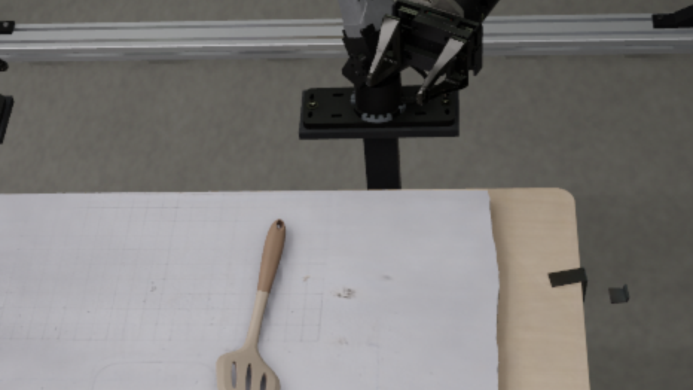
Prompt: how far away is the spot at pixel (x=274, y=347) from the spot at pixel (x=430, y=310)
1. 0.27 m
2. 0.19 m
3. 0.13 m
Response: 2. 0.19 m

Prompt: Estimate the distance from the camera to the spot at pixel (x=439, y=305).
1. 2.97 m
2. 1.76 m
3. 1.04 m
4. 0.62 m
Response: 2. 1.76 m

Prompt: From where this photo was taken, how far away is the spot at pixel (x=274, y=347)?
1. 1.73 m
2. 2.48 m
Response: 1. 1.73 m

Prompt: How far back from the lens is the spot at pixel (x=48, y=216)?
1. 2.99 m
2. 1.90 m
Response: 2. 1.90 m

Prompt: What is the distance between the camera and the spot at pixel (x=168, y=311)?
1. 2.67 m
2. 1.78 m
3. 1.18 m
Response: 2. 1.78 m

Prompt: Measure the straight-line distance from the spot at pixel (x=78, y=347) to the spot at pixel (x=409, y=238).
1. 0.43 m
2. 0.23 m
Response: 1. 0.43 m

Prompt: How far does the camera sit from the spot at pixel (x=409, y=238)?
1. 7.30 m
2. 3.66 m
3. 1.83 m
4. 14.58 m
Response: 3. 1.83 m

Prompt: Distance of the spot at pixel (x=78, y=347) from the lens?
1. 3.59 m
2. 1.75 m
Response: 2. 1.75 m

